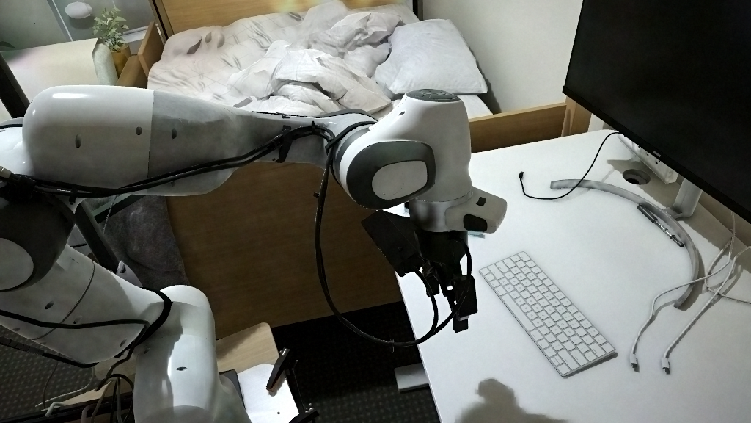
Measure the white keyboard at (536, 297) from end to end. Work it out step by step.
Real size ≈ 27.3 cm
Endpoints: (505, 258), (590, 364)
Size in pixels = sqrt((590 - 505)^2 + (364 - 258)^2) = 136 px
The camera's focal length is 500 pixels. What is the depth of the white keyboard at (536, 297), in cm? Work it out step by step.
Depth = focal length * real size / size in pixels = 500 * 27.3 / 136 = 100.4 cm
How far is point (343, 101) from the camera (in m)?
2.024
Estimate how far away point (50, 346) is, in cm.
58.7
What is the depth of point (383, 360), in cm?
197.3
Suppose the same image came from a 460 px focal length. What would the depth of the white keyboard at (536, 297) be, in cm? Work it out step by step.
Depth = focal length * real size / size in pixels = 460 * 27.3 / 136 = 92.3 cm
